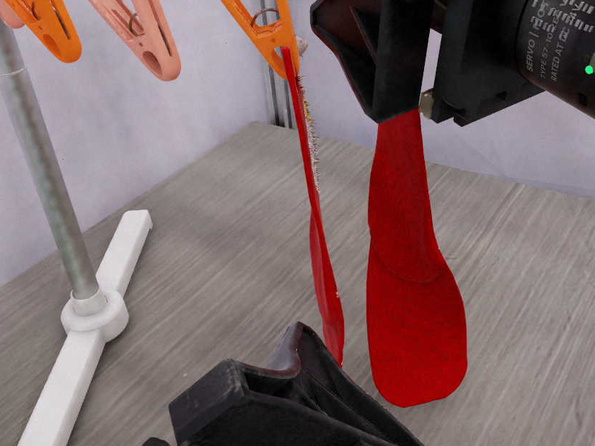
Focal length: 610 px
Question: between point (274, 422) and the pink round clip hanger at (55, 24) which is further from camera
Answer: the pink round clip hanger at (55, 24)

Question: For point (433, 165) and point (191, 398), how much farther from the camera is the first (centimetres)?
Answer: ~63.7 centimetres

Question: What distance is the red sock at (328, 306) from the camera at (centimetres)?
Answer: ~34.2 centimetres

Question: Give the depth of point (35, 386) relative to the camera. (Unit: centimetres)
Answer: ~53.8 centimetres

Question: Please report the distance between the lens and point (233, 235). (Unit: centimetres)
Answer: ~69.8 centimetres

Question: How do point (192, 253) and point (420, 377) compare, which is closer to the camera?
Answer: point (420, 377)

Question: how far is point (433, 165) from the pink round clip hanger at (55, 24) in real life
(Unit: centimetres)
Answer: ~56.2 centimetres

